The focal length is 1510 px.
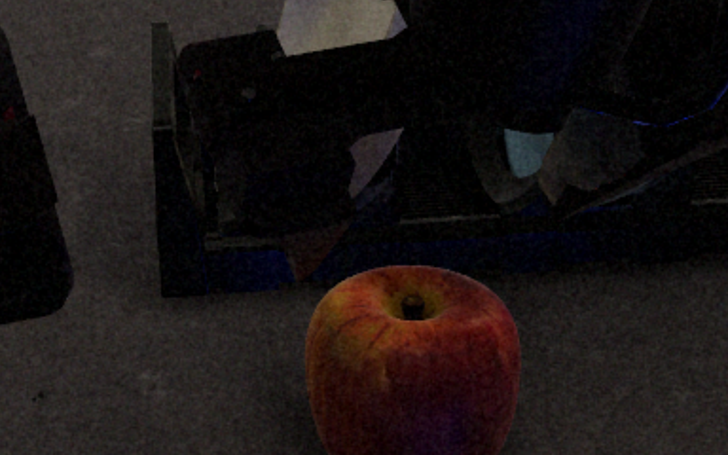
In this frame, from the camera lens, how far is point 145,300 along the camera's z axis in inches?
24.20

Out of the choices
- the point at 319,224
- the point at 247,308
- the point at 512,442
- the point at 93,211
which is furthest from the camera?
the point at 93,211

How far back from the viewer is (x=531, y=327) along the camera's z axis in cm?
59.7

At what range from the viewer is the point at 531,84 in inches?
14.50

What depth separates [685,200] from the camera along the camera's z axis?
627mm

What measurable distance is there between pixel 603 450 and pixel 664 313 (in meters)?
0.094

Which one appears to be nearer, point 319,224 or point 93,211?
point 319,224

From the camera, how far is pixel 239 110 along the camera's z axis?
14.50 inches

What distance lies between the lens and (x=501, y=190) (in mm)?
648

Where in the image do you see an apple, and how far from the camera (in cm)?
(397, 397), 47.1 cm

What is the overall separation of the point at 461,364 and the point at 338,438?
50mm

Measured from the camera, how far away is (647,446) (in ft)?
1.742

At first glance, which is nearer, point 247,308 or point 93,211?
point 247,308

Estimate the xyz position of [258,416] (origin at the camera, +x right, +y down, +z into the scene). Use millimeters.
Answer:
(-38, 68, 546)

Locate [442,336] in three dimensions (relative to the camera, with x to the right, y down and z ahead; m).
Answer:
(0.024, 0.034, 0.474)

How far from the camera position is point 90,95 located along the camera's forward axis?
79.2 centimetres

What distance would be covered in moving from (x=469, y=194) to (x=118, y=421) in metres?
0.209

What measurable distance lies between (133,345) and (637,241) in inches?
8.31
